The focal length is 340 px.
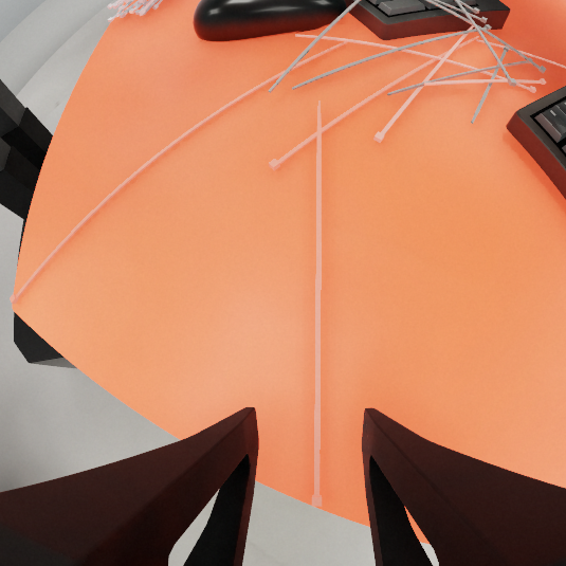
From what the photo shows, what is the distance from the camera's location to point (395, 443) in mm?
55

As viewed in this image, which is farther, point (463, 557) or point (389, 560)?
point (389, 560)

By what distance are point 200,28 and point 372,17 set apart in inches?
4.72

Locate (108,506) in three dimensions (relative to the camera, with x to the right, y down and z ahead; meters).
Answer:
(-0.021, 0.025, 0.029)

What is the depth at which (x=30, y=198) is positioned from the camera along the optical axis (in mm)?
465

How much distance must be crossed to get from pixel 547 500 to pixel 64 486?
0.060 m

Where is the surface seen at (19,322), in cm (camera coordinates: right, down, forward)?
(-69.7, 9.2, 69.2)

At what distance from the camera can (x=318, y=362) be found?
12.8 cm

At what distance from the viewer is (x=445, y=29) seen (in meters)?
0.183

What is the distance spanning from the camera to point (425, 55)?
0.173m

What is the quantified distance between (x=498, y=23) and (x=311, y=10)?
0.167 metres

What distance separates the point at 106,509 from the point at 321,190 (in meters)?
0.142

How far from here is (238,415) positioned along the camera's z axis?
8.0 cm

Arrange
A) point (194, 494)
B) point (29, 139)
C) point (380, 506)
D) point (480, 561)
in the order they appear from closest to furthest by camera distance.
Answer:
point (480, 561), point (194, 494), point (380, 506), point (29, 139)

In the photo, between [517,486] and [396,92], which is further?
[396,92]

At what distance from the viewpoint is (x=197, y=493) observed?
45mm

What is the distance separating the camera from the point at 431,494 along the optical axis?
0.116ft
